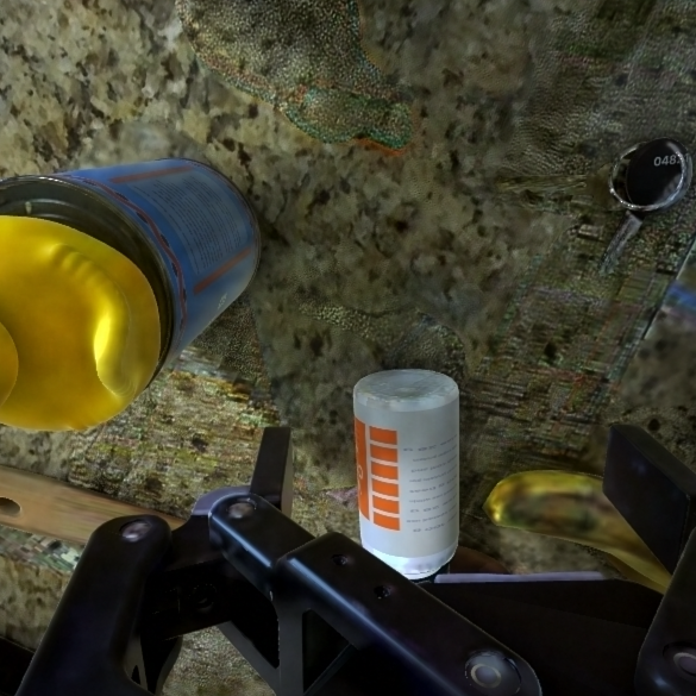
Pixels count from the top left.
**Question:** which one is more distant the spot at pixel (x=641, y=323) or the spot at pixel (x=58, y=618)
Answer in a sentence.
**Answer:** The spot at pixel (x=641, y=323) sits farther back.

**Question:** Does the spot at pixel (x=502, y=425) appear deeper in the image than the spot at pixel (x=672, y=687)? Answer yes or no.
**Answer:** yes

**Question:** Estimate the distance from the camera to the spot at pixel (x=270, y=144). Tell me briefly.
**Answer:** Roughly 265 millimetres from the viewpoint.

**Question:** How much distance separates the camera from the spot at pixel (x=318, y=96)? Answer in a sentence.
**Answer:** That's 256 millimetres.

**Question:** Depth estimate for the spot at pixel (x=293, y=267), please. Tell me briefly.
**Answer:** 284 millimetres or so.

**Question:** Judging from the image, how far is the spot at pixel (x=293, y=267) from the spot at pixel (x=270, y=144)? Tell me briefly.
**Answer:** ~56 millimetres

